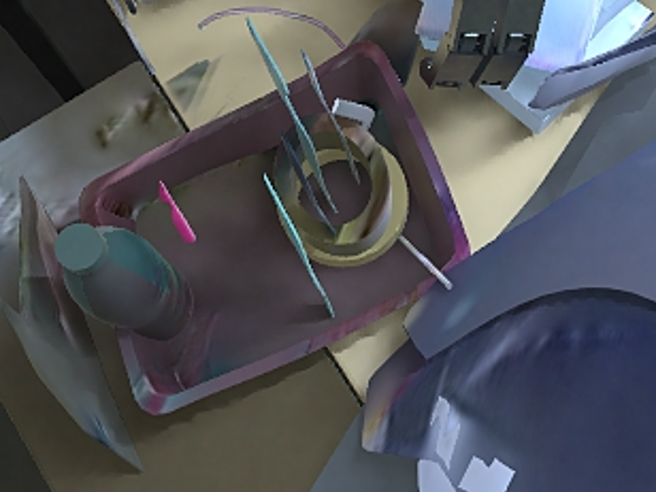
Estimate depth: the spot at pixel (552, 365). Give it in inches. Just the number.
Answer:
31.8
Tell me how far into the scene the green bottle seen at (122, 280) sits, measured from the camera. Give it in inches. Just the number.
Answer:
30.5
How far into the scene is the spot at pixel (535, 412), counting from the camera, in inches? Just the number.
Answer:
31.4
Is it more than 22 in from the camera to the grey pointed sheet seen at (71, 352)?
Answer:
Yes
